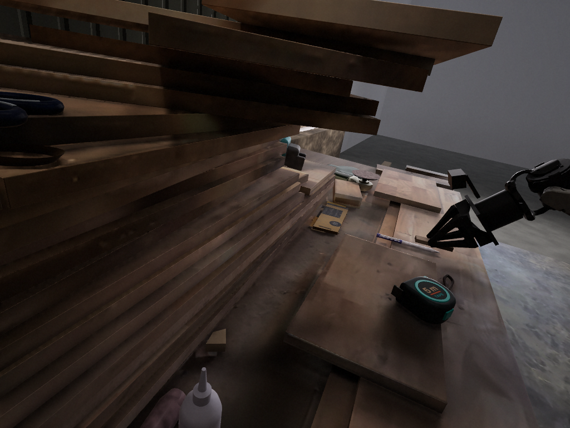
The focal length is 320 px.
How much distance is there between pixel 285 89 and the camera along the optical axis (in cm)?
33.8

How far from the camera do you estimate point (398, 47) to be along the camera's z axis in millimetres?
285

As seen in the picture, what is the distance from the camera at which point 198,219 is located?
1.333 feet

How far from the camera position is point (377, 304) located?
1.582 ft

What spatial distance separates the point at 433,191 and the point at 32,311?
111.9 centimetres

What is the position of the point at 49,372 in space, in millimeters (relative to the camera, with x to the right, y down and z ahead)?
(-174, 117, 233)

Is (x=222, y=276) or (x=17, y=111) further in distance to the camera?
(x=222, y=276)

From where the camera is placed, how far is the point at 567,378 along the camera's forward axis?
1.602m

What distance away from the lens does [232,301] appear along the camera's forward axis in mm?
475

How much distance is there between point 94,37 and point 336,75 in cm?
26.7

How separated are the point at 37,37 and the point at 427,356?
22.69 inches

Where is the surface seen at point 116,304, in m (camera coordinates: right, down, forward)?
(-0.151, 0.080, 0.282)

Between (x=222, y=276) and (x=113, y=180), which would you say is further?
(x=222, y=276)

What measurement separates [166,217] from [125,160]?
100 millimetres

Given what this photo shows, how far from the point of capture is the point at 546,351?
69.19 inches

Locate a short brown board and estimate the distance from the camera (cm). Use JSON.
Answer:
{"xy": [360, 302], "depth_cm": 47.8}

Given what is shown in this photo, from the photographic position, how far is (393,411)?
1.136 ft

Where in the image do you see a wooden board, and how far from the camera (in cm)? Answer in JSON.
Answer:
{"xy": [175, 149], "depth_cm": 26.0}

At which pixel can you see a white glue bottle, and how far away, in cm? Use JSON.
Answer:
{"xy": [205, 413], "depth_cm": 27.4}

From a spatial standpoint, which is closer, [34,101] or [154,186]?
[34,101]
